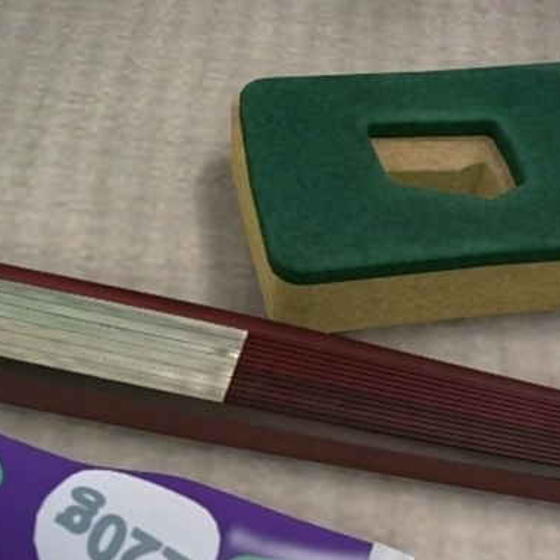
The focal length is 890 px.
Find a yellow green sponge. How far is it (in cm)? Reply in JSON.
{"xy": [331, 241], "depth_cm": 21.4}
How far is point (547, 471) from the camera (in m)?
0.207
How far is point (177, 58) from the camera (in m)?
0.290
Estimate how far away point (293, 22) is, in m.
0.304
